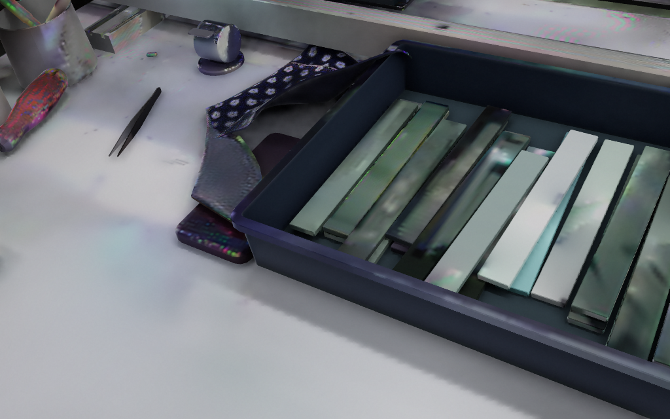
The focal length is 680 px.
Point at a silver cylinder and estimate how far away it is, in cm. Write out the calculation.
Location: (225, 49)
Edge pixels: (210, 20), (225, 74)
Size in pixels = √((225 - 210)² + (74 - 20)²) = 56 px
Real size ≈ 6.0 cm
Distance = focal length · real size / size in pixels = 680 · 6.0 / 56 = 72.9 cm
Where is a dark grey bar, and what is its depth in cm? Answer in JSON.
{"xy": [415, 219], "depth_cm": 53.1}
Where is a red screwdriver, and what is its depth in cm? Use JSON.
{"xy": [55, 81], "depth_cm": 73.1}
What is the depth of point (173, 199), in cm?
60.5
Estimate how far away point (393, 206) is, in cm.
54.5
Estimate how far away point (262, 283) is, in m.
0.519
